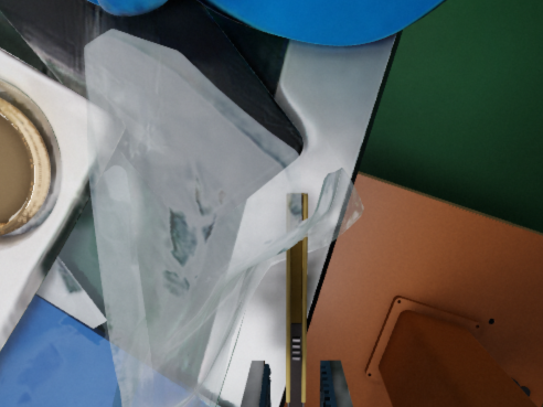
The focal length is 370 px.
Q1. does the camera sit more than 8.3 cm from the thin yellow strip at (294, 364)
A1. Yes

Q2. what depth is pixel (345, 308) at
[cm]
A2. 70.7 cm

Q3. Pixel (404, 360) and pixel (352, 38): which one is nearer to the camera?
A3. Pixel (352, 38)

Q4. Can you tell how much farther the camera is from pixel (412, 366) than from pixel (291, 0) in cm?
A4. 42.9 cm

